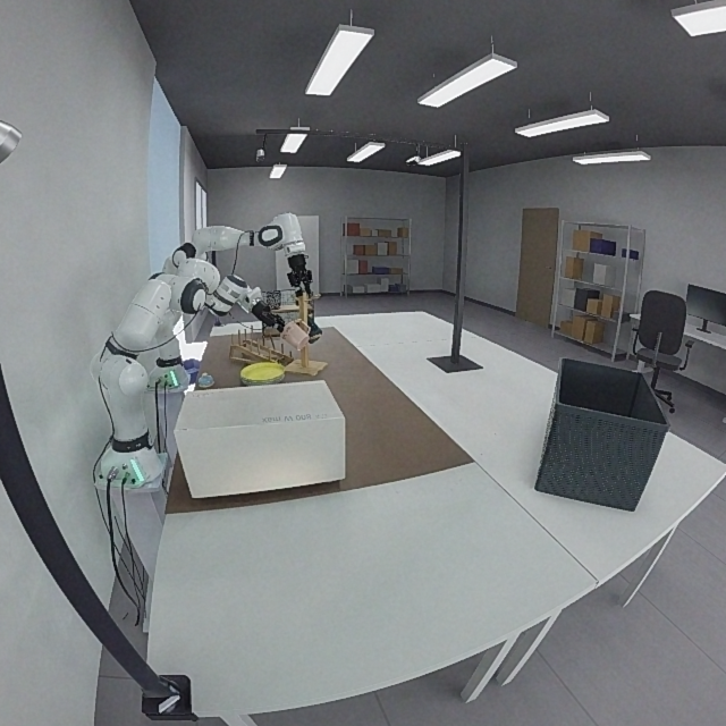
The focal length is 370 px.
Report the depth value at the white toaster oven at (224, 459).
72.7 cm.
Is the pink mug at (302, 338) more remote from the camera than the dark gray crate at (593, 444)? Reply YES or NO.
YES.
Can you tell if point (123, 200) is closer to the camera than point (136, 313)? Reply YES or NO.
NO.
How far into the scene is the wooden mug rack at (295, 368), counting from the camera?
159.5 cm.
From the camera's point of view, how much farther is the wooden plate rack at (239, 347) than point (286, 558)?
103.0 cm.
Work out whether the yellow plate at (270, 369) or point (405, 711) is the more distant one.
The yellow plate at (270, 369).
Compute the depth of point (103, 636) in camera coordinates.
24.8 cm.
